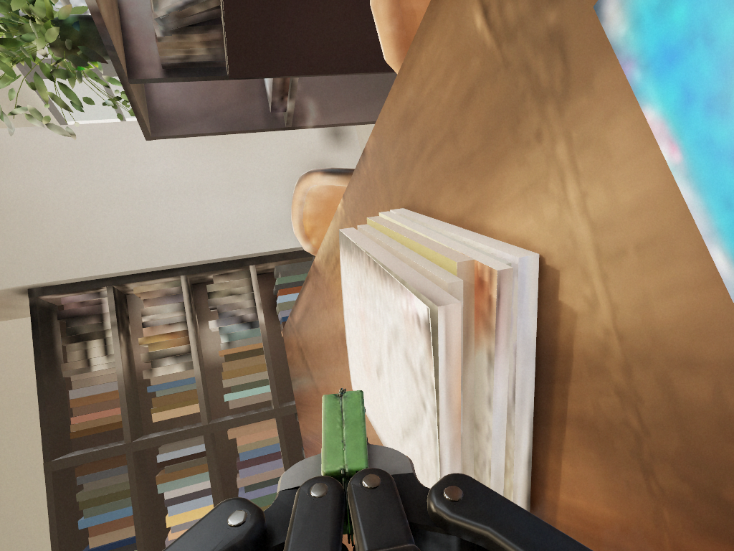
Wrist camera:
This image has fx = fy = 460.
The gripper's vertical error to point <634, 72>, expressed in its own frame, is 4.4 inches up.
Considering point <527, 283> and point <697, 166>, the one nearest the gripper tips turns out to be point <697, 166>.
In the photo, the book at <492, 361> is found to the right of the gripper.
Along the gripper's pointing direction, the book at <492, 361> lies ahead of the fingertips by 5.6 inches.
